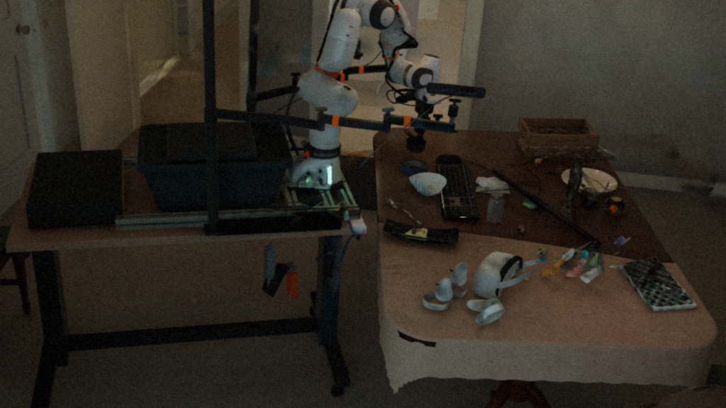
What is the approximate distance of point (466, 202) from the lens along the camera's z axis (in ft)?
9.941

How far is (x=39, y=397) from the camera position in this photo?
2943 millimetres

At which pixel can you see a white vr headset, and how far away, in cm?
[486,278], 248.1 cm

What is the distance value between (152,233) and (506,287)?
117.3 cm

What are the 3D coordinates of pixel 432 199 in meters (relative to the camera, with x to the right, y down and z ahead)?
(0.267, -0.018, 3.093)

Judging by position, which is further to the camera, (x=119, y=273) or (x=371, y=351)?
(x=119, y=273)

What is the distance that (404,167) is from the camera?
128.40 inches

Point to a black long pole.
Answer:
[558,215]

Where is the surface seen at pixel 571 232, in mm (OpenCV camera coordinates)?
(755, 104, 2925)

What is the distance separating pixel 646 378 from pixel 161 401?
1790 millimetres

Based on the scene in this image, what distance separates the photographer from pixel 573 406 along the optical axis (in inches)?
127.61

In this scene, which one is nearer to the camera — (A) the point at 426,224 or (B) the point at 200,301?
(A) the point at 426,224

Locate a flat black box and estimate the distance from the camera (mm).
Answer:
(84,202), 2649 mm

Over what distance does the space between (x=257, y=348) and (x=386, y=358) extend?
44.47 inches

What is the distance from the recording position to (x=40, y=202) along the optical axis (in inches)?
103.41

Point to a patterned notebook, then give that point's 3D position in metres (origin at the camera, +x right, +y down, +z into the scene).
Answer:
(661, 289), at (0.955, 0.274, 2.594)

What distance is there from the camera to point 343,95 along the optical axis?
2.779 m

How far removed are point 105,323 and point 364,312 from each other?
114.3 cm

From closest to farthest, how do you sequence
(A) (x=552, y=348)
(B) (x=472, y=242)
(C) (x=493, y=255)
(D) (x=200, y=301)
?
(A) (x=552, y=348) → (C) (x=493, y=255) → (B) (x=472, y=242) → (D) (x=200, y=301)

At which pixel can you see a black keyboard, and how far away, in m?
[452,196], 3.083 m

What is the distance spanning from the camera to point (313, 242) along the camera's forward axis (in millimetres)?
4219

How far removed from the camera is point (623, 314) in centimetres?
248.1
